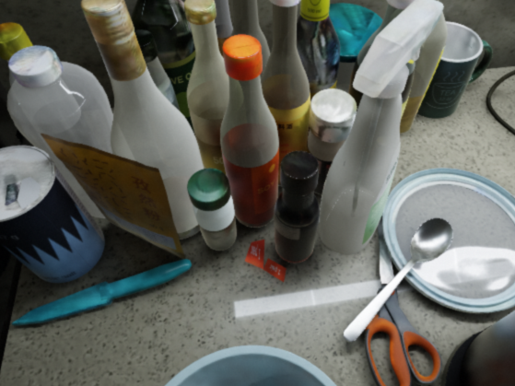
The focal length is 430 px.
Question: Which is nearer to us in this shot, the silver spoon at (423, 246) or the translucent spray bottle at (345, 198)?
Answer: the translucent spray bottle

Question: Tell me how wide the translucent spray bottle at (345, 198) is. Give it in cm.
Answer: 6.7 centimeters

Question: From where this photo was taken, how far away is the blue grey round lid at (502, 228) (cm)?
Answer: 52.3 centimeters

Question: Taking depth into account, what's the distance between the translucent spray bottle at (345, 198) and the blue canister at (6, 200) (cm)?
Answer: 30.2 centimeters

